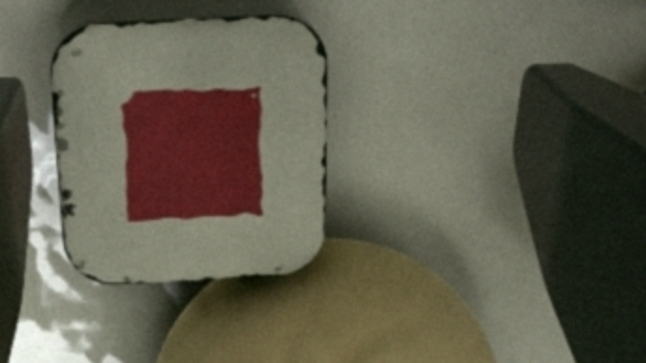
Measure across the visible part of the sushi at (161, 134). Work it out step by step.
True span ~ 4.1 cm
Endpoints: (54, 139), (326, 127)
Span in the image = sqrt((326 - 54)**2 + (139 - 127)**2) = 272 px
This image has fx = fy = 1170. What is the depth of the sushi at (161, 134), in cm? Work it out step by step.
Distance from the camera = focal length * true span / span in the image = 1170 * 4.1 / 272 = 17.6 cm
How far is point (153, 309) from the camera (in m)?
0.21
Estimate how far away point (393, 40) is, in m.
0.20
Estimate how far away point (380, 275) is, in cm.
18.9
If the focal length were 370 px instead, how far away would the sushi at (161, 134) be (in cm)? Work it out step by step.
Distance from the camera = focal length * true span / span in the image = 370 * 4.1 / 272 = 5.6 cm
